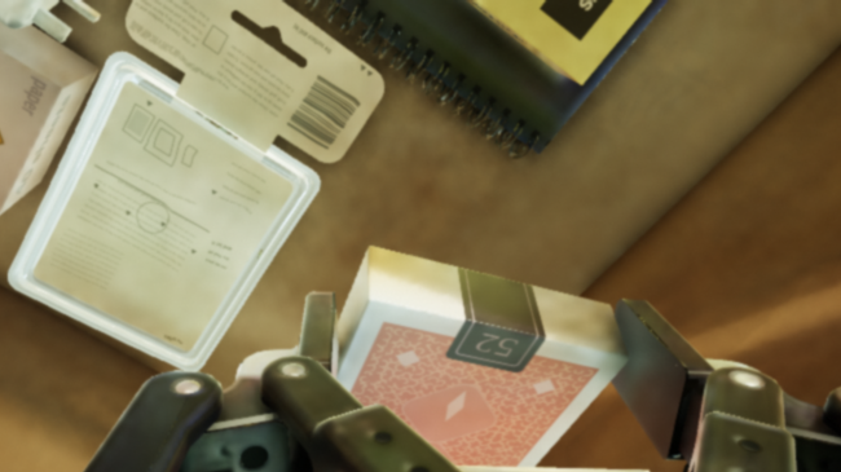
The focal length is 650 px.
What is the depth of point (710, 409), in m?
0.11
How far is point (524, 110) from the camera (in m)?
0.28
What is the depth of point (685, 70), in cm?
28.6
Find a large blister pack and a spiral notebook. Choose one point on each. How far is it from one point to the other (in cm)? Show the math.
Large blister pack: pixel (167, 154), depth ≈ 27.2 cm
Spiral notebook: pixel (481, 80), depth ≈ 27.4 cm
Offset across the image ≈ 13.6 cm
Depth offset = 27.4 - 27.2 = 0.2 cm
Straight-line distance = √(offset across the image² + depth offset²) = √(13.6² + 0.2²) = 13.6 cm
